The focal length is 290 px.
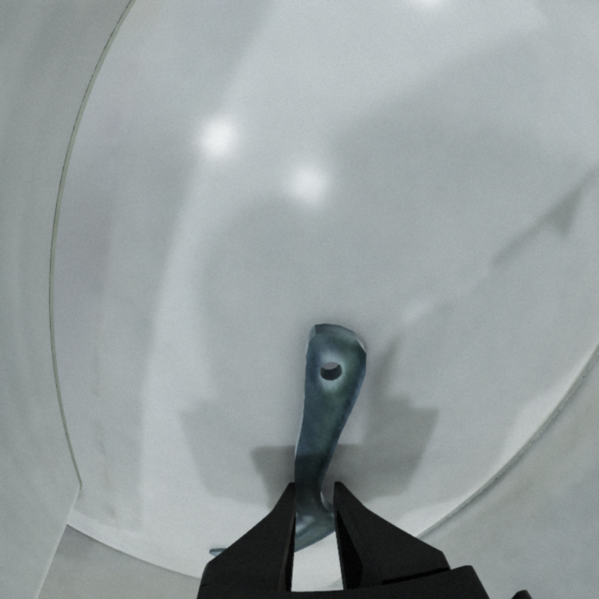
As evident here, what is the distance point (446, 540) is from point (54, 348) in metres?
0.250

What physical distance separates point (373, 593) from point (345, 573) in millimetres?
57

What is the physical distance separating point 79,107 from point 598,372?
0.248 metres

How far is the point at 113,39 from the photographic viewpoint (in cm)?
5.3

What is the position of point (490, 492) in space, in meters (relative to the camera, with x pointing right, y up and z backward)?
(0.118, -0.119, -0.125)

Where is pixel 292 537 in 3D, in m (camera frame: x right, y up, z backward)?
(-0.003, -0.102, -0.096)

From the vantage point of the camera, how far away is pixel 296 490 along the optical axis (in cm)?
11.4

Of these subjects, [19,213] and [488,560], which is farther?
[488,560]

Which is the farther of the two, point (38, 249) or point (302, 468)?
point (302, 468)

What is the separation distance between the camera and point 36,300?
7.5cm

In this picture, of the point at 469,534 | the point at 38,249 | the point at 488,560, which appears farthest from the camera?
the point at 469,534

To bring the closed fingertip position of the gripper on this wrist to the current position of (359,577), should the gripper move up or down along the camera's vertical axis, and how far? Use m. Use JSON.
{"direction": "down", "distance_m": 0.019}

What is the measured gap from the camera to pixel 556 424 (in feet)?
0.348

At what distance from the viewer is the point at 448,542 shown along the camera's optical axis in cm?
12.8

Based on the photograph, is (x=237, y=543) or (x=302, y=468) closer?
(x=237, y=543)

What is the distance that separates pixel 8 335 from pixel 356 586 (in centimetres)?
15.7

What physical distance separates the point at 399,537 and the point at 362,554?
0.042 ft

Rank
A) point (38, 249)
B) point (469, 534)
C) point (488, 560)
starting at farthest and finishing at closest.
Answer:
1. point (469, 534)
2. point (488, 560)
3. point (38, 249)

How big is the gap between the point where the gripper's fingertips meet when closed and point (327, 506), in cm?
1.6

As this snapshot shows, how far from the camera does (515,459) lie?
0.122m

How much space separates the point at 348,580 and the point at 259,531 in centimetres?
5.1

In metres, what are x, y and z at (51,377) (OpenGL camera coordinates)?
(-0.112, -0.035, -0.095)

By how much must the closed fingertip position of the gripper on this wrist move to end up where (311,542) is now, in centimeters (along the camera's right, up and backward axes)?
(0.0, -6.1, -2.0)

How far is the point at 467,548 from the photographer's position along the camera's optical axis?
11.0 centimetres

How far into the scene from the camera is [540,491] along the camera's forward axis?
9.1 cm

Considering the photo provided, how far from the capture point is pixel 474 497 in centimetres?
13.5

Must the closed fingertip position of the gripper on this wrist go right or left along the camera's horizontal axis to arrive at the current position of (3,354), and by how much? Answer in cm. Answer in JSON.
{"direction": "left", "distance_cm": 10.5}
